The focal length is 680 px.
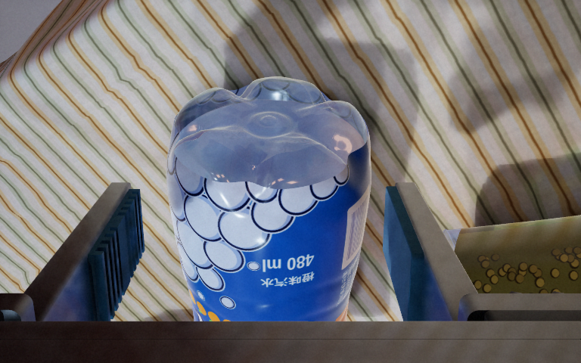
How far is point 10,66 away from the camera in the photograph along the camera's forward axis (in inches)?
11.00

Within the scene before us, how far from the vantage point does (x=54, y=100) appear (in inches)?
10.72

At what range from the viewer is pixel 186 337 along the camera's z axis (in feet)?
0.351

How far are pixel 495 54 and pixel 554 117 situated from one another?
1.23 inches

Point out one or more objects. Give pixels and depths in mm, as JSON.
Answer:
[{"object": "blue soda bottle", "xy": [294, 188], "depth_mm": 193}]

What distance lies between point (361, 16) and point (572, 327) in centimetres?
14.0

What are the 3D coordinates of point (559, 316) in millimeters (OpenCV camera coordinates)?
(47, 23, 119)

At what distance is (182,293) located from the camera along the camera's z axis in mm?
325

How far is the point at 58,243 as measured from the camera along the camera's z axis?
32.3 cm

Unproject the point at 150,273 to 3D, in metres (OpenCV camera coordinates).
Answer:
(-0.066, 0.043, 0.322)

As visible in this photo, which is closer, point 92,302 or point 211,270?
point 92,302

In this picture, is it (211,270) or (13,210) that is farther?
(13,210)

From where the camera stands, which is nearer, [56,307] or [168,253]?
[56,307]

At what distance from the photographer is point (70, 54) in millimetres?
258

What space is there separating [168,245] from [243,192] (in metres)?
0.123

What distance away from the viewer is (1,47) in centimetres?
119.6

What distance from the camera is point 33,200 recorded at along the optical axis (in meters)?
0.309

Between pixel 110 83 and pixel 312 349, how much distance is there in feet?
0.607
